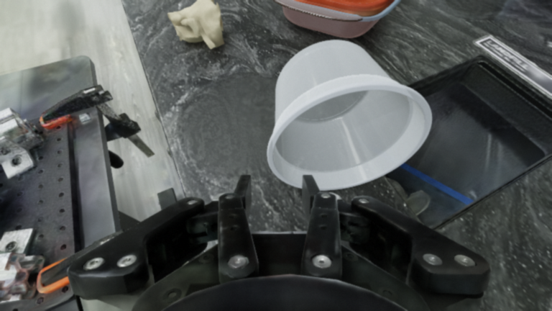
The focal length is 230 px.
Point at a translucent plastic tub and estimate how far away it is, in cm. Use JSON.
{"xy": [355, 111], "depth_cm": 24.1}
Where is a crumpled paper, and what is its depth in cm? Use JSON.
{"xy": [208, 28], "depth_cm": 29.9}
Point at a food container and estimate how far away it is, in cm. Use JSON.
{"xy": [322, 20], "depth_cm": 31.1}
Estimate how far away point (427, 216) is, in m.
0.59
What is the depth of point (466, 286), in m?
0.07
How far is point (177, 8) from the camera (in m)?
0.36
